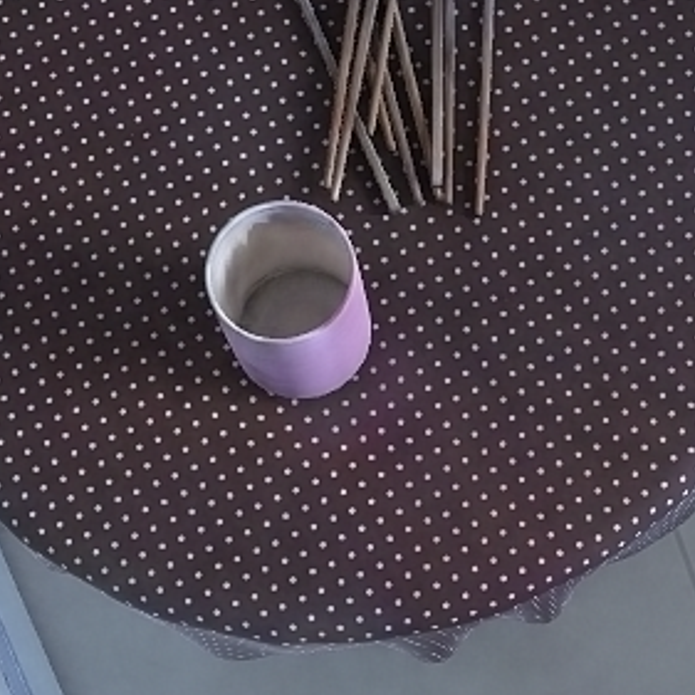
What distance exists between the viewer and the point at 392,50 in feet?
3.924

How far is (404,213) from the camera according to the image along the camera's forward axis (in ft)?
3.820

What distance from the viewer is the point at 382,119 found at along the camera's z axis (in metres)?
1.177

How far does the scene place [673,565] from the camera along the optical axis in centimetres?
180.9

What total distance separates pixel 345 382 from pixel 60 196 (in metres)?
0.212

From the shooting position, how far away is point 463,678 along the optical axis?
1.796 m

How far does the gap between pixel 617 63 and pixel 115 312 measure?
0.340 metres

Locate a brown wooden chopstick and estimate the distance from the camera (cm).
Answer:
(335, 124), 117.1 cm

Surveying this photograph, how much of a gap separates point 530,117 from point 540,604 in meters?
0.295

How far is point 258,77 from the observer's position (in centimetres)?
119.9

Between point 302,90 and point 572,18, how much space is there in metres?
0.172

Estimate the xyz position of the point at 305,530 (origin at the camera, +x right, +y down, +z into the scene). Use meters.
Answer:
(-0.024, 0.106, 1.113)

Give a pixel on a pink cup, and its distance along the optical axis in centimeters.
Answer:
[295,302], 115.0 centimeters

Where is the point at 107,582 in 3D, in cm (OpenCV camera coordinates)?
(-13.8, 13.6, 111.7)

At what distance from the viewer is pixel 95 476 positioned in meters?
1.133

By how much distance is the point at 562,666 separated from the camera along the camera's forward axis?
5.876ft
